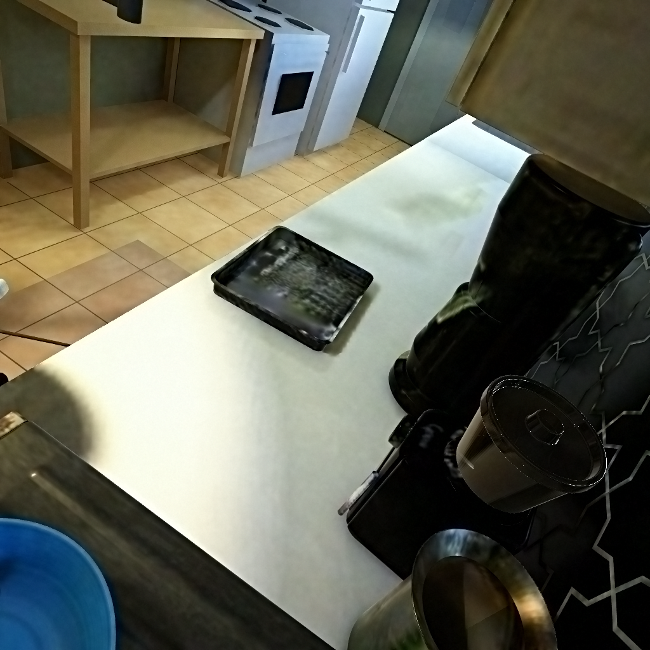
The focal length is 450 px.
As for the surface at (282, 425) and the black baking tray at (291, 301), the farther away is the black baking tray at (291, 301).
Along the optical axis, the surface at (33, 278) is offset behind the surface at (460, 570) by one hundred forty-eight centimetres.
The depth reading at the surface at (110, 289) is two hundred two centimetres.
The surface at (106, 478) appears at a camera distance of twenty-eight centimetres.
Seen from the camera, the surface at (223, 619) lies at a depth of twenty-four centimetres.
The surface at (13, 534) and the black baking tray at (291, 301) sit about sixty-eight centimetres from each other.
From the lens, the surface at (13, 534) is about twenty-one centimetres away.
